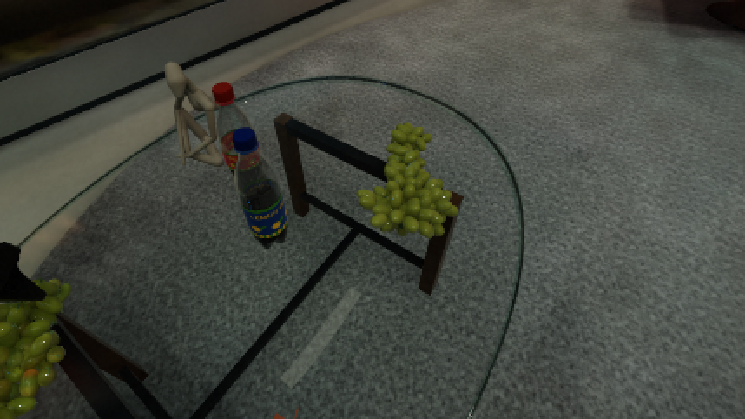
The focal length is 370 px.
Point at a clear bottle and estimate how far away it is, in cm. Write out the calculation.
Location: (264, 207)
Opposite edges: (239, 203), (280, 189)
Size in pixels = √((280 - 239)² + (203 - 189)²) = 43 px
Physical size ≈ 6.2 cm
Depth = focal length · physical size / size in pixels = 370 · 6.2 / 43 = 53.3 cm
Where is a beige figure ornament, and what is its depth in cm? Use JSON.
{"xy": [179, 82], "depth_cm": 62.8}
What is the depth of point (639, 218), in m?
1.080
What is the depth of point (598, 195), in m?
1.142
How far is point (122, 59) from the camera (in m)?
1.555
